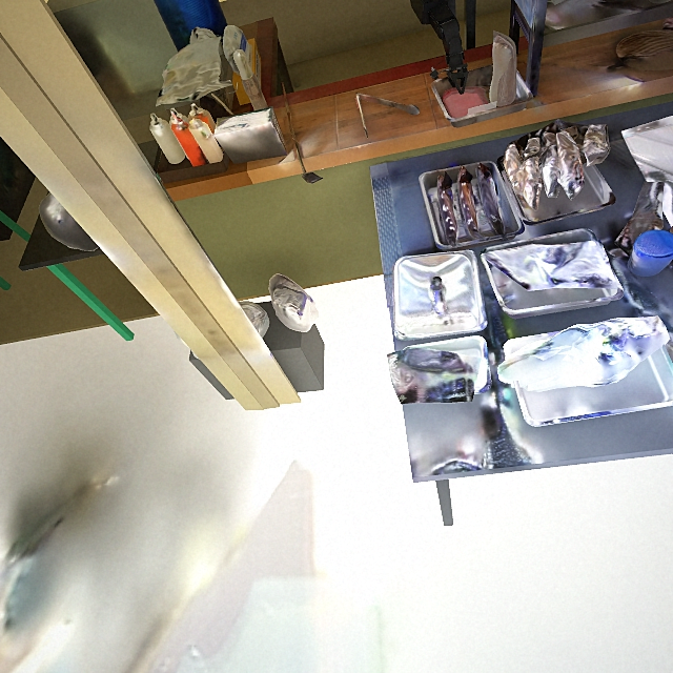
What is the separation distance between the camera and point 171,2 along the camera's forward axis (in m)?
2.429

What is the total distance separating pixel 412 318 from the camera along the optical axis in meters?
1.592

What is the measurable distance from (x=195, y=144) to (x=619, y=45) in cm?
174.7

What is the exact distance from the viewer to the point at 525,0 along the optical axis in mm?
1790

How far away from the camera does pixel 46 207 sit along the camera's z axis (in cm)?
199.7

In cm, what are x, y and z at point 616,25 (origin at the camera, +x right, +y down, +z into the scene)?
(98.9, -109.7, 176.8)

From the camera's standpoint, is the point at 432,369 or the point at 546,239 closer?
the point at 432,369

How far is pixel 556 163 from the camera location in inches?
68.96

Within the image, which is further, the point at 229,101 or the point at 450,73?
the point at 229,101

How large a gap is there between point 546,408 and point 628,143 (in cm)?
112.8

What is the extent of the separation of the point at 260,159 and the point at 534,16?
113.8 cm

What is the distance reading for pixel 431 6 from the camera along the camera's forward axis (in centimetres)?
199.3

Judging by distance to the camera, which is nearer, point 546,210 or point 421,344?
point 421,344

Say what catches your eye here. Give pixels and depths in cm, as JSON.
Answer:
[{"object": "fish", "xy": [487, 182], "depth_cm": 183.8}, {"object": "brown ridged slab", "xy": [646, 57], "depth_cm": 192.1}, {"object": "foil wrapped food", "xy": [530, 179], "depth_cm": 176.8}, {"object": "silver box", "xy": [265, 130], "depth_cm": 198.8}]

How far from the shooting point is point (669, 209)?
1.652 metres

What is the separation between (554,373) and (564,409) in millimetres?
101

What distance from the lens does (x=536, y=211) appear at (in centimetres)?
177.7

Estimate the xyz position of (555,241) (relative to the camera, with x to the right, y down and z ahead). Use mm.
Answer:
(719, -312, 1643)
